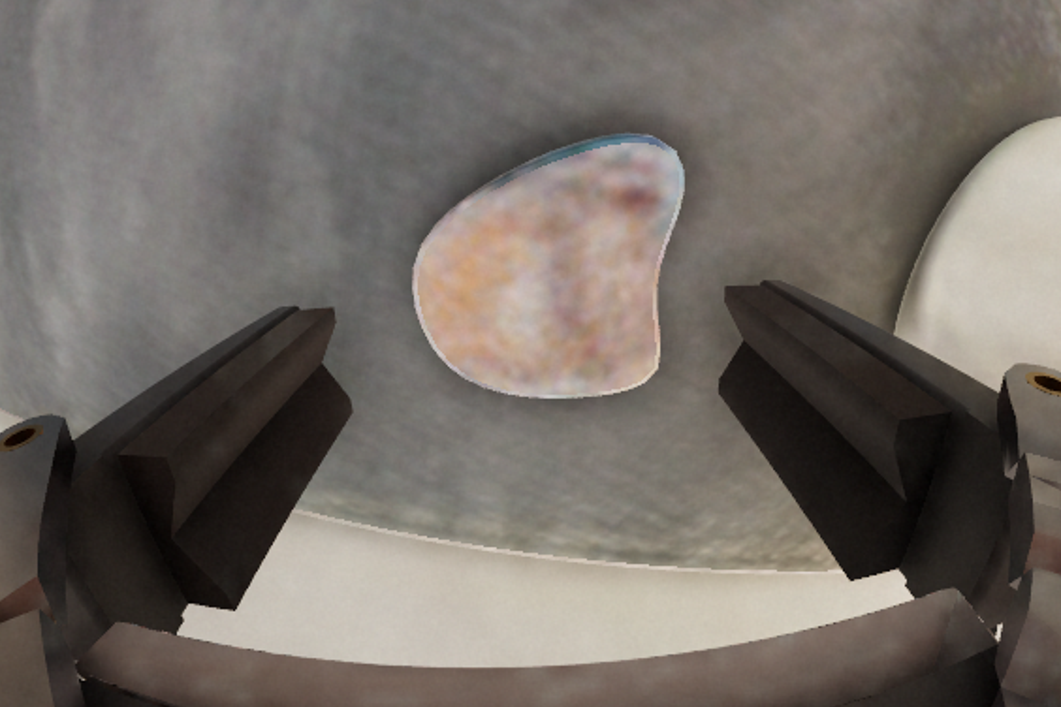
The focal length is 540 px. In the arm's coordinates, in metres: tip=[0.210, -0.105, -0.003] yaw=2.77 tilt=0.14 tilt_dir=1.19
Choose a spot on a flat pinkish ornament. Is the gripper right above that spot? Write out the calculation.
Flat pinkish ornament: pixel (574, 256)
Where the gripper would land: (530, 317)
Offset right in the image ≈ 0.010 m
Offset up in the image ≈ 0.013 m
Image right, in the arm's axes = (cos(yaw), sin(yaw)) = (cos(2.77), sin(2.77)) = (-0.932, 0.363)
Image up, in the arm's axes = (-sin(yaw), cos(yaw)) = (-0.363, -0.932)
Move = offset right * image right + offset up * image up = 0.010 * (-0.932, 0.363) + 0.013 * (-0.363, -0.932) = (-0.014, -0.008) m
Target = tip + move = (0.210, -0.105) + (-0.014, -0.008) = (0.196, -0.113) m
Distance to move = sqrt((-0.014)^2 + (-0.008)^2) = 0.016 m
Lined up (within 0.02 m)? 0.016 < 0.02, so yes
